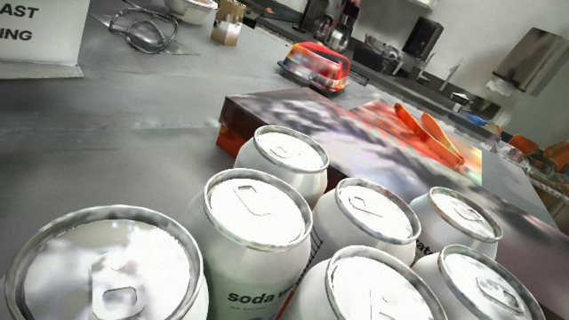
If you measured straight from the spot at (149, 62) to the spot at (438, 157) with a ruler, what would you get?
543 mm.
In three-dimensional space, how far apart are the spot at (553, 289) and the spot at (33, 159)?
481 mm.
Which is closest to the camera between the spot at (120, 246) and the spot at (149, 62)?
The spot at (120, 246).
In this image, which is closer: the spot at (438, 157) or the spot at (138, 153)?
The spot at (138, 153).
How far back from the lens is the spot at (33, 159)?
290 mm.
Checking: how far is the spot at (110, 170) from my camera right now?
315 mm.
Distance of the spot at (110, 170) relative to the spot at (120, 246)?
233 mm.
